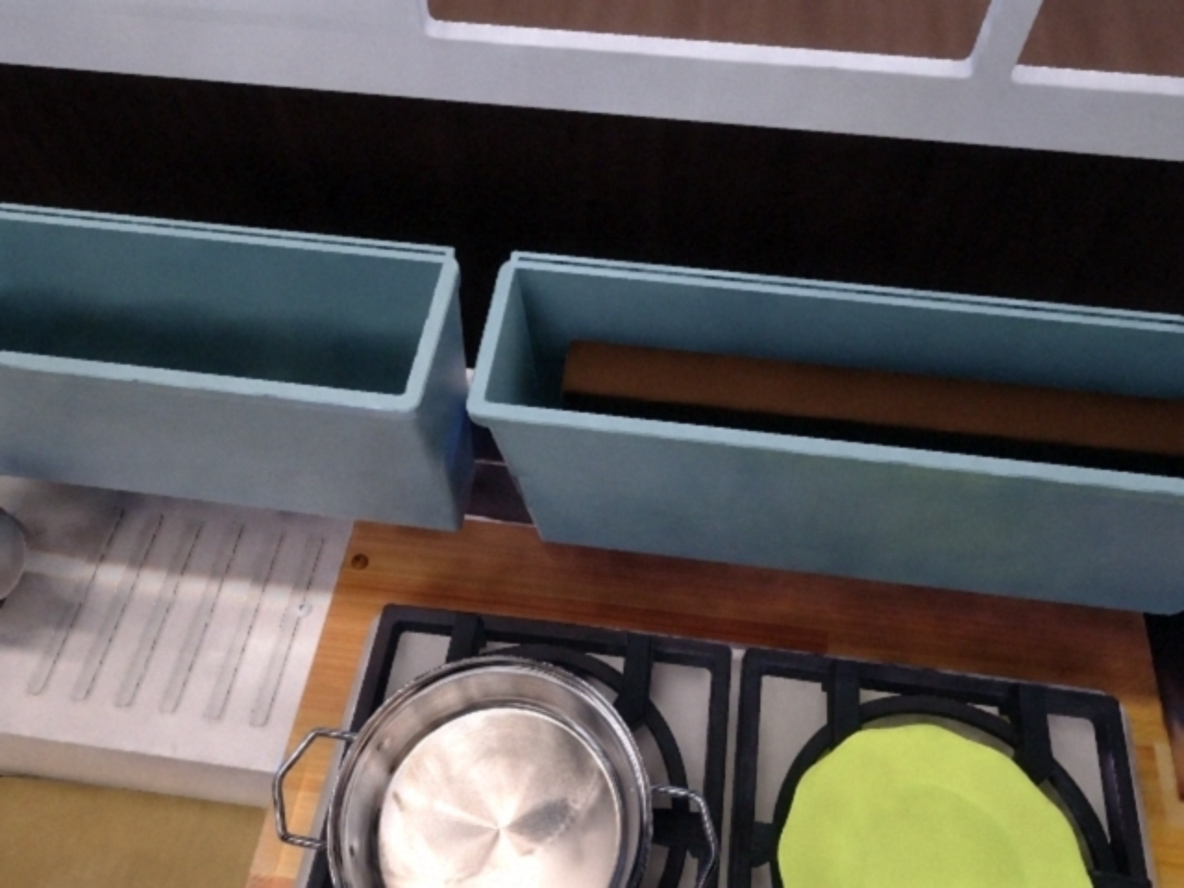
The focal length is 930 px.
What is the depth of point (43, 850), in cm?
42.5
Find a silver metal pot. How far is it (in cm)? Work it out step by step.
Position in the image: (498, 752)
Endpoints: (277, 771), (647, 771)
Apparent span = 647 - 277 = 370 px
True span ~ 11.6 cm
Depth = focal length * true span / apparent span = 930 * 11.6 / 370 = 29.2 cm
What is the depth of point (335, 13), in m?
0.205
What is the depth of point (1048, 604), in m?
0.383
